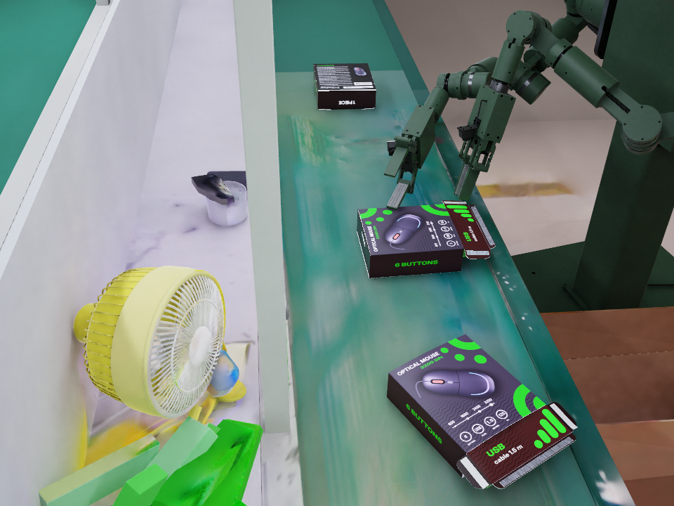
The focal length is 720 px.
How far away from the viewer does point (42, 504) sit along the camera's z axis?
837 mm

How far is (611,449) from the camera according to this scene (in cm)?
134.4

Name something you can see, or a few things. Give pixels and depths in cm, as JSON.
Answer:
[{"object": "white container", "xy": [237, 210], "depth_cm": 148.8}]

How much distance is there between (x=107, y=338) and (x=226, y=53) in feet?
5.041

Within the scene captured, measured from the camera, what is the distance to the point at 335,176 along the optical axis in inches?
65.86

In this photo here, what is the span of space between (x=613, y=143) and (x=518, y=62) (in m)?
0.518

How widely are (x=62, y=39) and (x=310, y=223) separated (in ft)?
4.272

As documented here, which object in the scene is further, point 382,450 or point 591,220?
point 591,220

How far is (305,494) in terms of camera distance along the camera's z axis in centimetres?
99.0

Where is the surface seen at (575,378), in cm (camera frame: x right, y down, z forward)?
(58.1, 30.6, 171.6)

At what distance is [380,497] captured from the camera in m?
0.984

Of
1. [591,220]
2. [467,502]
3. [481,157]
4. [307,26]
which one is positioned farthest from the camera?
[481,157]

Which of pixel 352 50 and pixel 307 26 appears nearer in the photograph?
pixel 352 50

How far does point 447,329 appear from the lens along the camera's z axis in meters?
1.256

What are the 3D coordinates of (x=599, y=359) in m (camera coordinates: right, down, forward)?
(0.628, 0.255, 1.685)

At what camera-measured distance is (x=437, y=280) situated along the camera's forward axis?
1.368 metres

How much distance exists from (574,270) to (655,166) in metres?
0.535

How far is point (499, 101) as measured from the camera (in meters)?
1.367
